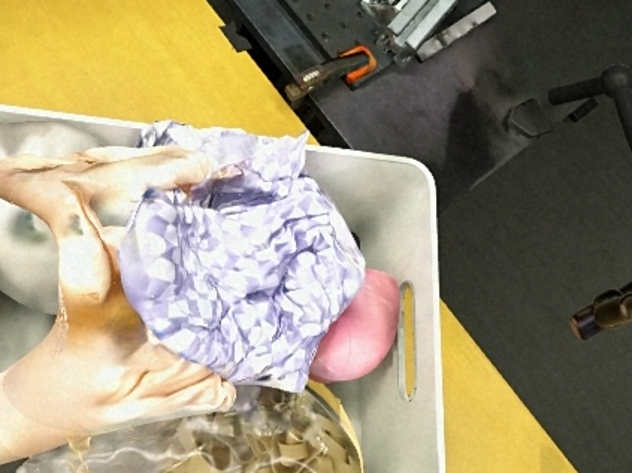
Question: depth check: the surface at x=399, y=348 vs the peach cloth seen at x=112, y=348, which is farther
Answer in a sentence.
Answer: My answer is the surface at x=399, y=348.

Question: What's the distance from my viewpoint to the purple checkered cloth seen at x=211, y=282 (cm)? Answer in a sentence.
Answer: I'd say 69cm.

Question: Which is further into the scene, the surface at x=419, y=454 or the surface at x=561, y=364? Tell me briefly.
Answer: Looks like the surface at x=561, y=364.

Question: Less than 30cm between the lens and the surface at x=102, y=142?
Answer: No

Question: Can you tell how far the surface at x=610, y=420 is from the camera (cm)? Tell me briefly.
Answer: Close to 179cm.

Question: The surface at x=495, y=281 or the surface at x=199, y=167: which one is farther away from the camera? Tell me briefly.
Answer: The surface at x=495, y=281.

